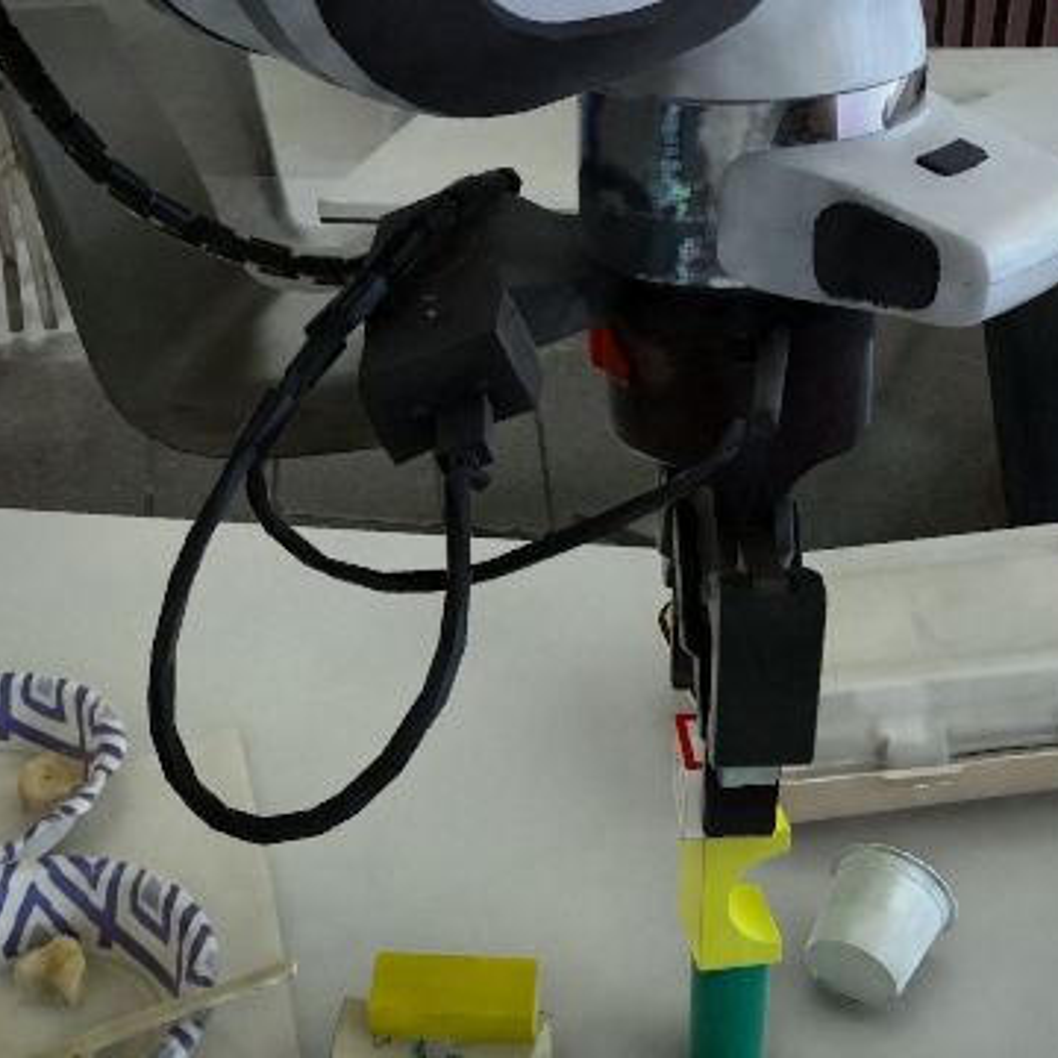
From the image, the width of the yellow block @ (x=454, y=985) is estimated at 3 centimeters.
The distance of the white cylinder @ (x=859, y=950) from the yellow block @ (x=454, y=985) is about 15 centimeters.
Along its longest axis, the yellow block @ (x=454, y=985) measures 6 centimeters.
